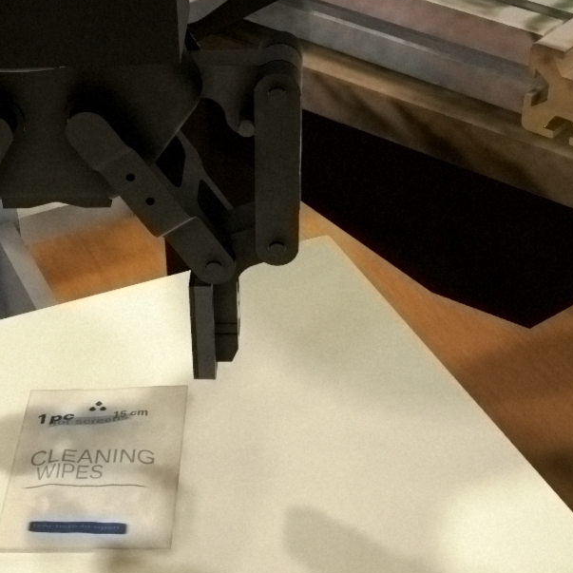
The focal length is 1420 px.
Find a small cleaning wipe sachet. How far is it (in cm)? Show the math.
Location: (80, 439)
Opposite edges: (12, 466), (179, 467)
Apparent span = sqrt((179 - 12)^2 + (467 - 466)^2) = 167 px
Actual span ≈ 5.7 cm
Distance = focal length * actual span / apparent span = 1420 * 5.7 / 167 = 48.5 cm
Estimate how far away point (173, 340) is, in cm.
52.9
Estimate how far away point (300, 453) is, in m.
0.475
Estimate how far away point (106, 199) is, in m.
0.396
